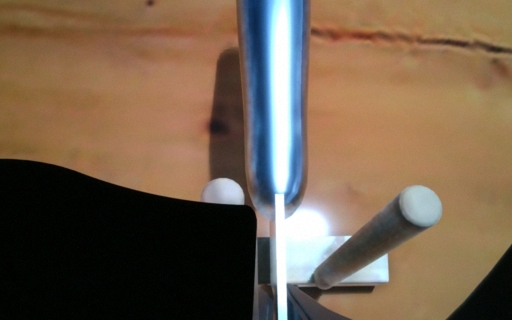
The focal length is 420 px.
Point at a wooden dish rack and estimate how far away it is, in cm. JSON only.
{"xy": [359, 265], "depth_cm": 12.6}
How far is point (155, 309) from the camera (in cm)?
2.5
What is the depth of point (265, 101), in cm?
10.8
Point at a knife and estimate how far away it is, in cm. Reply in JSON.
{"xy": [285, 88], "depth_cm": 10.9}
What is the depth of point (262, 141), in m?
0.11
